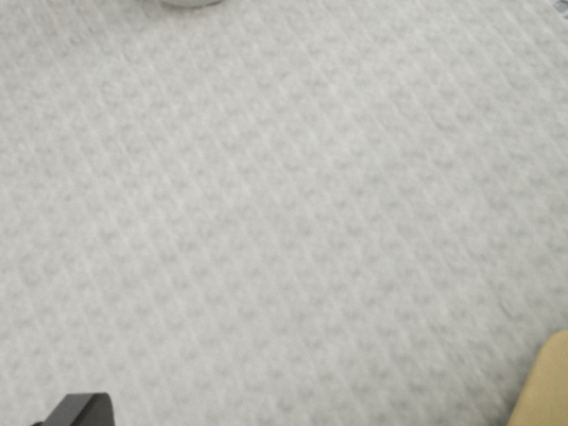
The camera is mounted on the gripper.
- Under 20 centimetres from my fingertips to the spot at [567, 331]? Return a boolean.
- true
